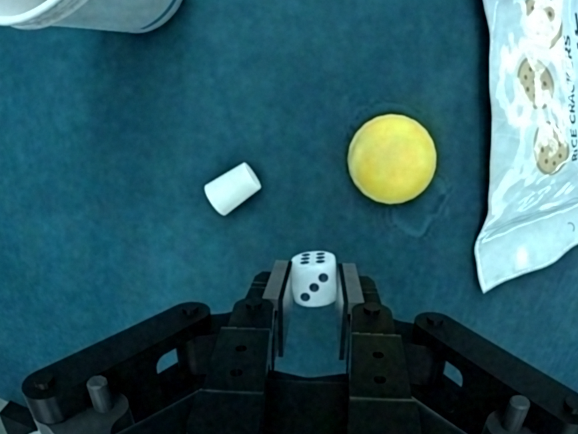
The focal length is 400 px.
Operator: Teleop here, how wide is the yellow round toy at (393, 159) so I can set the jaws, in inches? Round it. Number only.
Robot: 2
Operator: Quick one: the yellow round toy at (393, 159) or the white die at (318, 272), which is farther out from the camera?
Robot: yellow round toy
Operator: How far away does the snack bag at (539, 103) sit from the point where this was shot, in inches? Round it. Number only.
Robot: 7
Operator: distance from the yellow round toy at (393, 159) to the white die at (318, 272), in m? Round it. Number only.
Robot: 0.07
